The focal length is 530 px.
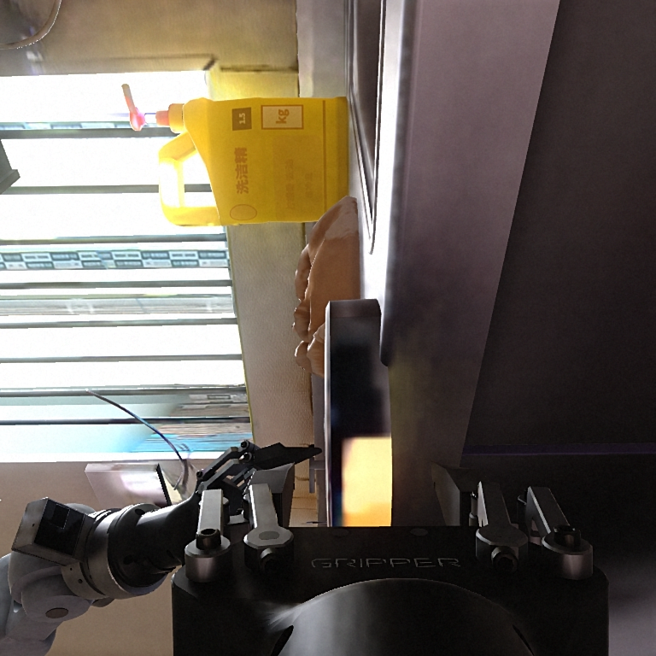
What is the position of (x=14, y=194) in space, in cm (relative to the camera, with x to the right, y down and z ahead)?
(-50.2, -21.4, 85.5)

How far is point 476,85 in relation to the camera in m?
0.169

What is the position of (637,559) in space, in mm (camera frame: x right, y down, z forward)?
(223, 166, 383)

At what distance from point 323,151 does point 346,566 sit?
1.817 feet

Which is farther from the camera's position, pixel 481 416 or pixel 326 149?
pixel 326 149

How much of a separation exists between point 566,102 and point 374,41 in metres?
0.417

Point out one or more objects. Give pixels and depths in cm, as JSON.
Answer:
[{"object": "yellow dish soap jug", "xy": [248, 178], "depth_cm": 61.8}]

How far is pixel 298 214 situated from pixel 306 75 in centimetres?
21.3

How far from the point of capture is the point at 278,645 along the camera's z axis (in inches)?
3.57

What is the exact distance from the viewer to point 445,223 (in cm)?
19.8

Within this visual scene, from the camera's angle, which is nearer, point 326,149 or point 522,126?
point 522,126

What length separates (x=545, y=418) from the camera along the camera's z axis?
0.962 ft

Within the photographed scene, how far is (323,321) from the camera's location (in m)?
0.455

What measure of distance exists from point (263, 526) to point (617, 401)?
23.5cm

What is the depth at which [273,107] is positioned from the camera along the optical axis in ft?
1.980

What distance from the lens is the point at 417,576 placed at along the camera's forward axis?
113 mm

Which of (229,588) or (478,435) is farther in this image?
(478,435)

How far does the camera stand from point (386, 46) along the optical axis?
232 mm
